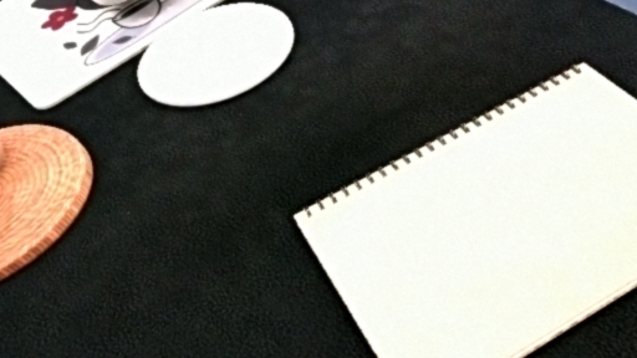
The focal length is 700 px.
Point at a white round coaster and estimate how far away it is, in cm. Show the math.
Pixel: (176, 70)
Endpoints: (144, 90), (288, 18)
Span in pixels = sqrt((288 - 144)^2 + (90 - 18)^2) = 161 px
True span: about 12.4 cm
Distance = focal length * true span / span in pixels = 700 * 12.4 / 161 = 53.9 cm
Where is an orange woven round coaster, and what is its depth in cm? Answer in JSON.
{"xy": [51, 162], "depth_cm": 48.8}
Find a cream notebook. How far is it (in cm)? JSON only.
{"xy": [539, 168], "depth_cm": 40.4}
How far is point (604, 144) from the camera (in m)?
0.407
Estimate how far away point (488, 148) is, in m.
0.422
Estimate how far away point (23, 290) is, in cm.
42.8
